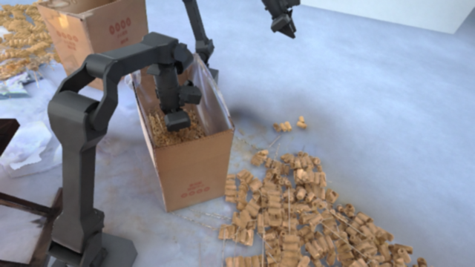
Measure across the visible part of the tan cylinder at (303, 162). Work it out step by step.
Actual size ≈ 11.3 cm
Endpoints: (289, 163), (320, 161)
Apparent size = sqrt((320 - 289)^2 + (163 - 161)^2) = 31 px
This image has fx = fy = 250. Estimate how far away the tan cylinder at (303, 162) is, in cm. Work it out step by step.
Distance from the camera = focal length * actual size / apparent size = 250 * 11.3 / 31 = 91.1 cm
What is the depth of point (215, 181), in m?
0.76
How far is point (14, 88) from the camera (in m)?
1.04
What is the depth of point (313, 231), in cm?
78.9
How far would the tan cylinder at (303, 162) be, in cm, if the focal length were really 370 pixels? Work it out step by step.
Distance from the camera = focal length * actual size / apparent size = 370 * 11.3 / 31 = 134.9 cm
